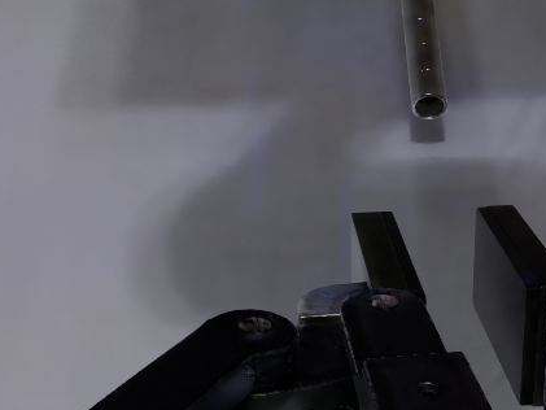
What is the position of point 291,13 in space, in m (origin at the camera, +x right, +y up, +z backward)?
(0.014, 0.146, -0.689)

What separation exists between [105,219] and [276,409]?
465 millimetres

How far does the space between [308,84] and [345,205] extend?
0.11 m

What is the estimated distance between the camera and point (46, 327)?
0.53 meters

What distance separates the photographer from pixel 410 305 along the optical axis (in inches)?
5.02

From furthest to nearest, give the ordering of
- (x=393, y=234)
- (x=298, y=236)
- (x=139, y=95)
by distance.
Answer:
(x=139, y=95), (x=298, y=236), (x=393, y=234)

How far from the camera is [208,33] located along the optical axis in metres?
0.68

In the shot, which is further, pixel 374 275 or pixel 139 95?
pixel 139 95

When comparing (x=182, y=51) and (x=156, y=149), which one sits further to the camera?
(x=182, y=51)

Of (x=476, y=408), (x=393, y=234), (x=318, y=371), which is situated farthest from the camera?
(x=393, y=234)

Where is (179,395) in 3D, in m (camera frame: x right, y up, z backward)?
(-0.011, -0.022, -0.108)

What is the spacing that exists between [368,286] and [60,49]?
0.58m

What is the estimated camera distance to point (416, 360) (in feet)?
0.34

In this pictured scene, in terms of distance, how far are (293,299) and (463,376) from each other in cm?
42.6

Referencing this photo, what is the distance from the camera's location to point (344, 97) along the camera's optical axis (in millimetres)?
628

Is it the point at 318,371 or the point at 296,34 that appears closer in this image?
the point at 318,371

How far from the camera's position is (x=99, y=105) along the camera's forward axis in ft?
2.09

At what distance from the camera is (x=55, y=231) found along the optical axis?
22.40 inches

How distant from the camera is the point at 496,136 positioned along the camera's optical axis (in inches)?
23.39

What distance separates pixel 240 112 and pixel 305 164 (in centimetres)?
6.7

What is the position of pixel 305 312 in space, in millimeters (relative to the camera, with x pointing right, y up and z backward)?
(5, -16, -138)

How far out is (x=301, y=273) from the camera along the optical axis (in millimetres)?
537

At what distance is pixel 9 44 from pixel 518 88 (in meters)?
0.37
